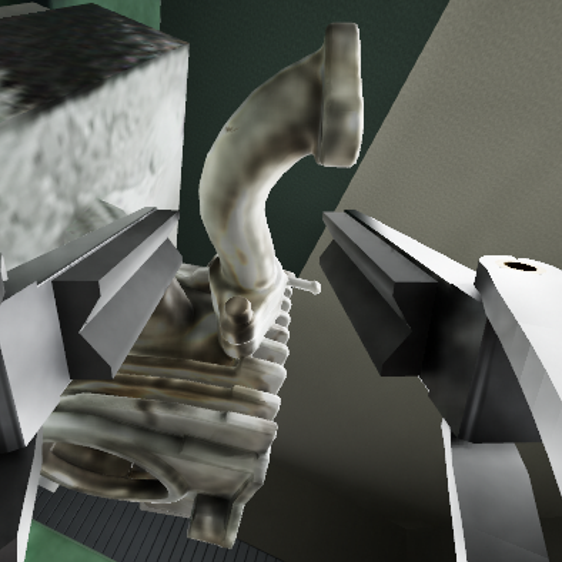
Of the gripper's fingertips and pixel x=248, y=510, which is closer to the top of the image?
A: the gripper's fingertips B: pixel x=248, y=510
A
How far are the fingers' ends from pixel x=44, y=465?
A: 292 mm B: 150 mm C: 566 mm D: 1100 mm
B
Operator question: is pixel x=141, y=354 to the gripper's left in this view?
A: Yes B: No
A
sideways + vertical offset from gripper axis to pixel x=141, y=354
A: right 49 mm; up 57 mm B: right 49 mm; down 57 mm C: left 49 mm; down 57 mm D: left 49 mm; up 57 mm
C
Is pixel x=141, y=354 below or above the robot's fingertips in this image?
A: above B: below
B
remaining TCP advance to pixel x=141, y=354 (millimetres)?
11 mm
